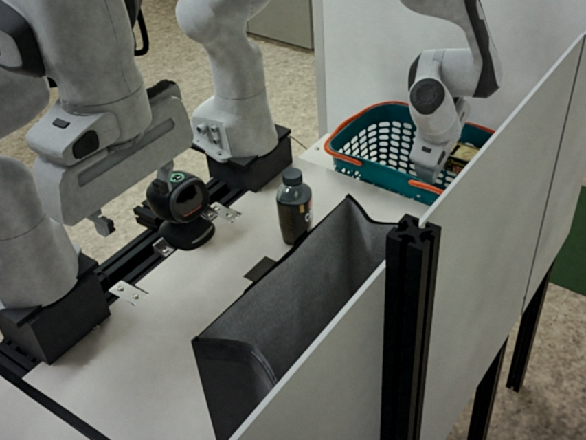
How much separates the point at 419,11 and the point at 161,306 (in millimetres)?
717

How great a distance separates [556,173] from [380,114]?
0.55 m

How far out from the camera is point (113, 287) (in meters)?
1.31

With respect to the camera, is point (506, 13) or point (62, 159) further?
point (506, 13)

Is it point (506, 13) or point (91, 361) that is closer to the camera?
point (91, 361)

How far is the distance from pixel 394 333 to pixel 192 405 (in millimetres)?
488

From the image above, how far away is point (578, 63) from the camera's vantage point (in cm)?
106.4

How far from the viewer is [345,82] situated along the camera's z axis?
1791 mm

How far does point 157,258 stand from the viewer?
1372mm

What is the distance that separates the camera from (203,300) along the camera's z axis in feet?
4.15

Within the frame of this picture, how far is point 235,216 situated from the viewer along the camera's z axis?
1.45 metres

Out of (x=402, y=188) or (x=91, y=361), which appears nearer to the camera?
(x=91, y=361)

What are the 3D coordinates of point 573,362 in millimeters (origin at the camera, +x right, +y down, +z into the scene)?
(871, 442, 2058)

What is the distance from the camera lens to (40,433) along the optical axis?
1068mm

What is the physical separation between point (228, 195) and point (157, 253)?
8.93 inches

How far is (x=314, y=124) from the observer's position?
126.15 inches

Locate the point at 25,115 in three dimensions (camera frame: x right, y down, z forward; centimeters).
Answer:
(-38.4, -15.1, 98.0)
